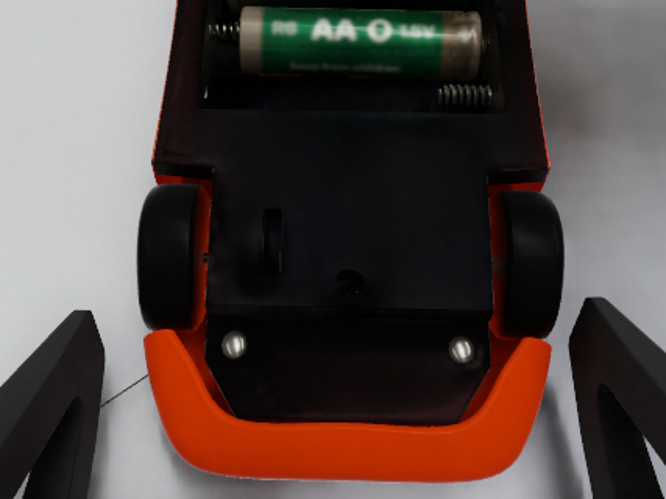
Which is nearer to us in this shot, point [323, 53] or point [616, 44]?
point [323, 53]
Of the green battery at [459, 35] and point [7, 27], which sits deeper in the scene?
point [7, 27]
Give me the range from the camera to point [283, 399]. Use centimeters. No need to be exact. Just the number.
12
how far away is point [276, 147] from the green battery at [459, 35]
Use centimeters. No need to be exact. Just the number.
4
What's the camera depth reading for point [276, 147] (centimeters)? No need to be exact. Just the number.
13
